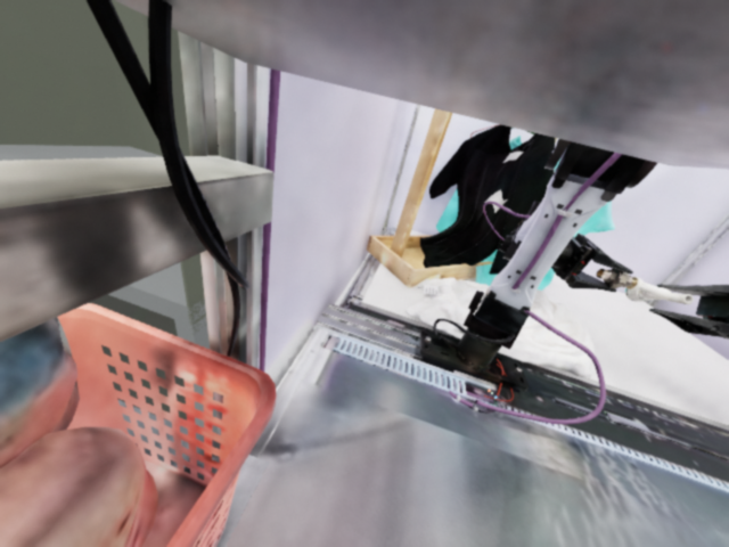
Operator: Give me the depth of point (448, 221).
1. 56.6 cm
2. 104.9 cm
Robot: 2.
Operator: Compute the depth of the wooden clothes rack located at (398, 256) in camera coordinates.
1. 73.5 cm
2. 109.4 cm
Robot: 1.
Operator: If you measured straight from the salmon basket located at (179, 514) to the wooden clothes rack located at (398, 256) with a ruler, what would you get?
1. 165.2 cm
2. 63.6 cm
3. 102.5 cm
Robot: 2.
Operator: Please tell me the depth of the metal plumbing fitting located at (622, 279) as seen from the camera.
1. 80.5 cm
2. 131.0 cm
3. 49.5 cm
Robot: 3.
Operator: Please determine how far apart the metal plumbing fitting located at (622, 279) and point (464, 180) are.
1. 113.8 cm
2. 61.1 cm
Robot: 2.
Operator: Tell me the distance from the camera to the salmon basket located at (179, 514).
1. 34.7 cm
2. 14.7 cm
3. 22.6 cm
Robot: 3.
